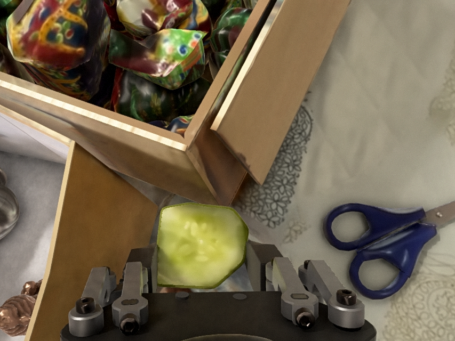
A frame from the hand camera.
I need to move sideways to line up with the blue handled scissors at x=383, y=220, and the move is 13.4 cm to the right.
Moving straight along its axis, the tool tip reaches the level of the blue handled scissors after 5.2 cm.
